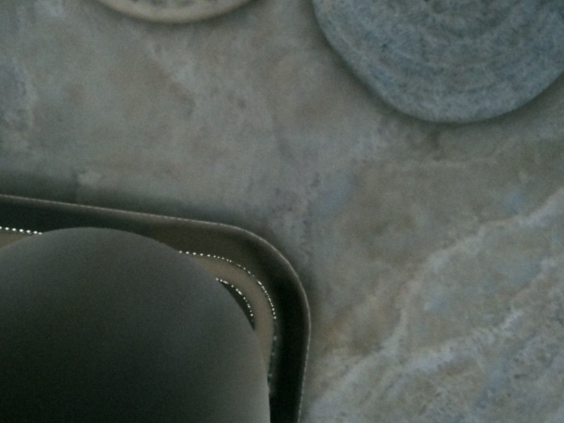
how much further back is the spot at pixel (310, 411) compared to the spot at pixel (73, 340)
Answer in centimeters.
~15.7 centimeters.
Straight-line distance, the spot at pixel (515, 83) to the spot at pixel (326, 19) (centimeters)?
~7.0 centimeters.
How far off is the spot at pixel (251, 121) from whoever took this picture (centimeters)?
~23.2 centimeters.
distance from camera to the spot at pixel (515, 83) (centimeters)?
~22.4 centimeters.
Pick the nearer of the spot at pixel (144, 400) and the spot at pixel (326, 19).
The spot at pixel (144, 400).
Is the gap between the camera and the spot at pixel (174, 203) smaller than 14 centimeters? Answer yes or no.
No.
